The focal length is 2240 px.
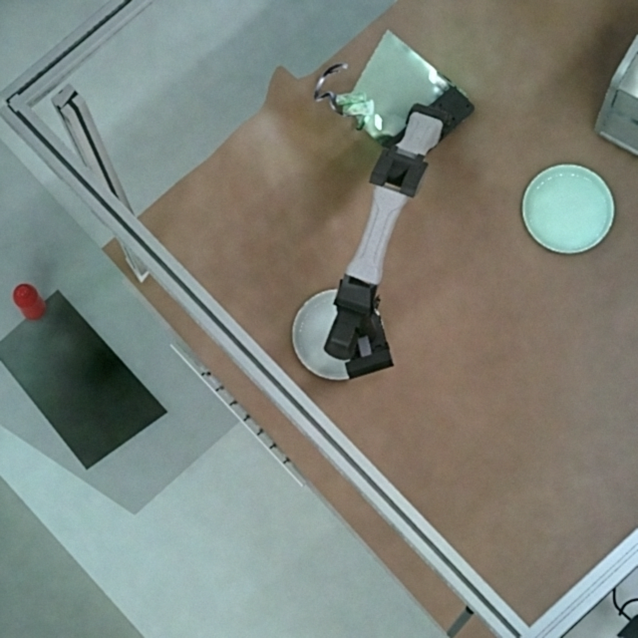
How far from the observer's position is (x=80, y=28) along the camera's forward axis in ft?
11.359

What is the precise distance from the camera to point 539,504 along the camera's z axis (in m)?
4.475

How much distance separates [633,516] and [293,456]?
69.0cm

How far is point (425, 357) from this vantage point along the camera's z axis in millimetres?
4537

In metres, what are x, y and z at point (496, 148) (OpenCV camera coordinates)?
(0.367, -0.353, 4.620)

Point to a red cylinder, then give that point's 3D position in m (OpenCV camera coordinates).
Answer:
(32,303), at (-0.664, -0.036, 5.183)

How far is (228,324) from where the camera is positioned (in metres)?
3.365

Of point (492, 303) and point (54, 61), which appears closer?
point (54, 61)

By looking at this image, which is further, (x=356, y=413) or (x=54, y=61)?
(x=356, y=413)

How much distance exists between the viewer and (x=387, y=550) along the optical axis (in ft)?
14.641

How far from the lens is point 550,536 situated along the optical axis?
4462mm

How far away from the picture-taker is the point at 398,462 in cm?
449.7

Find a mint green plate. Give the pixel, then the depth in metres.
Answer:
[580,196], 4.595 metres

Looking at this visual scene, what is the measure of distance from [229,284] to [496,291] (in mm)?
545

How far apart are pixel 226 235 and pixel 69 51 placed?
1.171 meters

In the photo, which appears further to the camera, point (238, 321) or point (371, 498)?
point (238, 321)

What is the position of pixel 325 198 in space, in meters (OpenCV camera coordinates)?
(0.013, -0.247, 4.606)

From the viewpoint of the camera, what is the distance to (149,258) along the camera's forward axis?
11.113ft

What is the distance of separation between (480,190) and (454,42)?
0.324 meters
